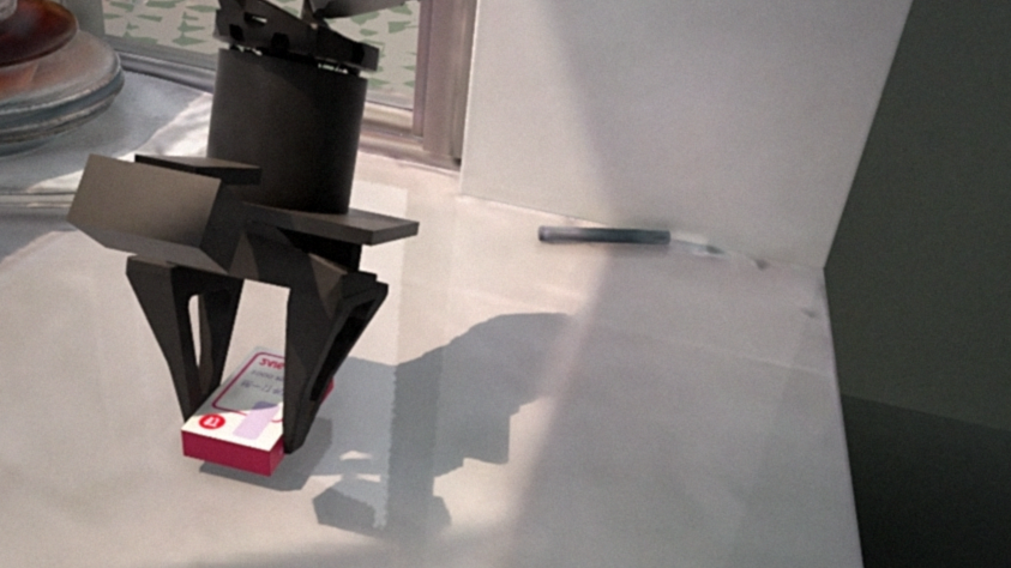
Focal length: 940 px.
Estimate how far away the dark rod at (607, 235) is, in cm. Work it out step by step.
Physical span ≈ 9.3 cm
Edges: (537, 233), (670, 237)
Apparent span = √((670 - 537)² + (237 - 233)²) = 133 px
Depth = focal length · physical span / apparent span = 940 · 9.3 / 133 = 65.7 cm
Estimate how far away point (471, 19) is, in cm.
65.4
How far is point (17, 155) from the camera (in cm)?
59.0
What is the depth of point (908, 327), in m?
1.84
